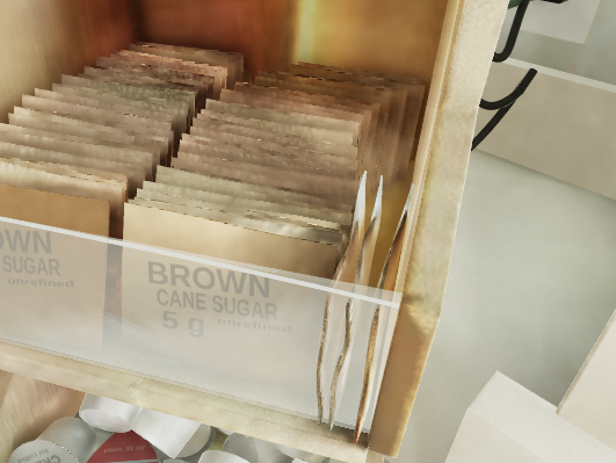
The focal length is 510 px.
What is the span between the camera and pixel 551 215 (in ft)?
1.631

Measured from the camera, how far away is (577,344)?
36.1 centimetres

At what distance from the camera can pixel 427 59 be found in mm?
237

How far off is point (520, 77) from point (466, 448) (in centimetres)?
44.6

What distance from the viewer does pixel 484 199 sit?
51.4cm

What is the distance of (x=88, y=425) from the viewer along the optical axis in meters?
0.249

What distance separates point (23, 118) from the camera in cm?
18.0

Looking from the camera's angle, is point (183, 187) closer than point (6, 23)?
Yes

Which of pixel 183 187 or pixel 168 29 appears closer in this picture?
pixel 183 187

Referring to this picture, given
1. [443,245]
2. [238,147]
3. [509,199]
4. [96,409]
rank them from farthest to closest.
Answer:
[509,199], [96,409], [238,147], [443,245]

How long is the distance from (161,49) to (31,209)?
136 mm

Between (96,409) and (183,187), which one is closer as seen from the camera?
(183,187)

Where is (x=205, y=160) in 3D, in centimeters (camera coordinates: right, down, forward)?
(-3.3, -2.3, 16.5)

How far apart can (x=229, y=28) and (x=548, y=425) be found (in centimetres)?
22.2

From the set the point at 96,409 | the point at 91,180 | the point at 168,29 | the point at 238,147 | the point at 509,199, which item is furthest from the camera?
the point at 509,199

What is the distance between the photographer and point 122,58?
242mm

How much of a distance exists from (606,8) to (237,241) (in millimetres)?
504

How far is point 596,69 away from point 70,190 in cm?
52.5

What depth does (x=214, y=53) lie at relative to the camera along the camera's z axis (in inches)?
9.78

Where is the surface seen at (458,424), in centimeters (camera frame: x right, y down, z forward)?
(8.9, 11.4, 30.1)

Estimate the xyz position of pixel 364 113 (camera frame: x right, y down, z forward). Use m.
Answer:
(0.023, -0.048, 0.207)

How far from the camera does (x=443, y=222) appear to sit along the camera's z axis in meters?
0.111

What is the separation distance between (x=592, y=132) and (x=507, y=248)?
17.0cm
